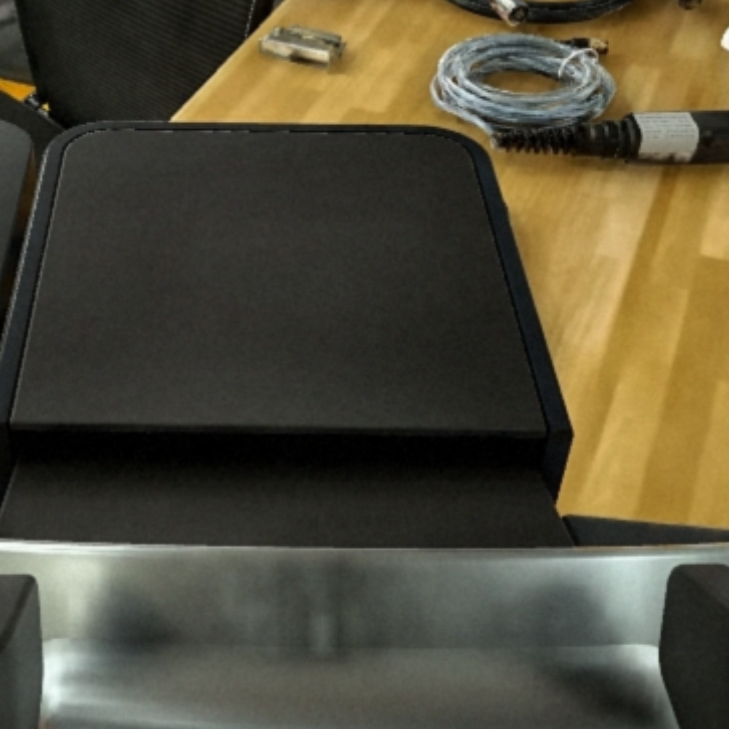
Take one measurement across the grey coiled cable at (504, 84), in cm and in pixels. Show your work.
Actual size: about 13.6 cm
Endpoints: (440, 84), (614, 84)
Size in the image = 614 - 440 = 174 px
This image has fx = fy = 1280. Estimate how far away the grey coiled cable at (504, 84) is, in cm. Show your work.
Depth = focal length * actual size / size in the image = 1280 * 13.6 / 174 = 100.0 cm
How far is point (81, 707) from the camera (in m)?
0.109
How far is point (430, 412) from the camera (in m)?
0.261
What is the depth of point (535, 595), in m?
0.111
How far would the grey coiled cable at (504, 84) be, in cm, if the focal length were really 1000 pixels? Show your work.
Depth = focal length * actual size / size in the image = 1000 * 13.6 / 174 = 78.2 cm
